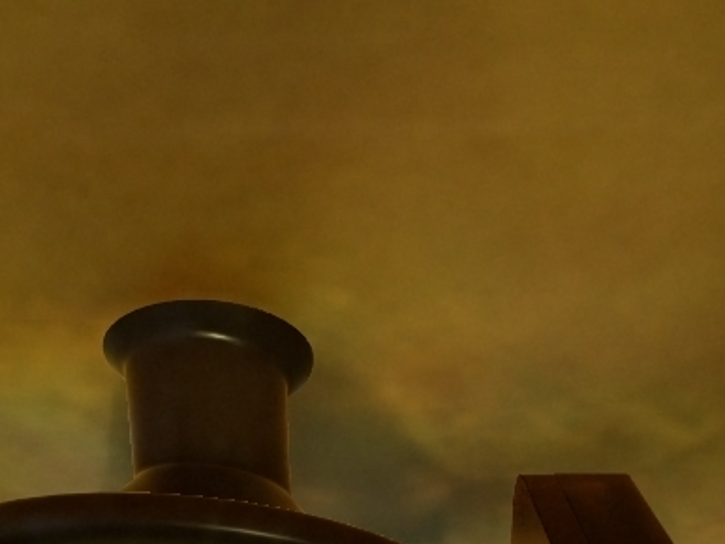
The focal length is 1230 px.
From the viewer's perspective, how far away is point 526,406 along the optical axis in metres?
0.085

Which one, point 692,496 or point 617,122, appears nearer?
point 617,122

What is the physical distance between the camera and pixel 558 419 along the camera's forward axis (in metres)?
0.086

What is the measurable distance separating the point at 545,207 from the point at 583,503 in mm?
16

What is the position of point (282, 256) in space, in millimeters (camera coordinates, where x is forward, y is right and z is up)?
(70, -5, 1)

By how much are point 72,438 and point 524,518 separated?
3.7cm

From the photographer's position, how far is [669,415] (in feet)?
0.282

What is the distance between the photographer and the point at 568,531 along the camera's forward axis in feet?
0.207

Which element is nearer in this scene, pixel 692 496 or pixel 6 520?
pixel 6 520

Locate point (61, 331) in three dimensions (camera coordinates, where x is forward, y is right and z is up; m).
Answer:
(0.077, -0.019, -0.004)

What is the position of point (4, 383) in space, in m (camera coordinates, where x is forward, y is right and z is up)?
(0.083, -0.024, -0.008)

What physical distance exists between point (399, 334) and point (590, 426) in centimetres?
1.9

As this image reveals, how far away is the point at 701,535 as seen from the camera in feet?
0.341

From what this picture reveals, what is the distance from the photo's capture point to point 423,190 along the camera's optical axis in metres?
0.065

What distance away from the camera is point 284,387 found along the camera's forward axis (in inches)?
3.03

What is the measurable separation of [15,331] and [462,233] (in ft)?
0.097

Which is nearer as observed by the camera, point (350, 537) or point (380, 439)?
point (350, 537)

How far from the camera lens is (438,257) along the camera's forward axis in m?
0.070

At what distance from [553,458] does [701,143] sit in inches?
1.44

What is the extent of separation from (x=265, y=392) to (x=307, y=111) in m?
0.021

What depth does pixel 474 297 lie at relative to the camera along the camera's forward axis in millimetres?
74
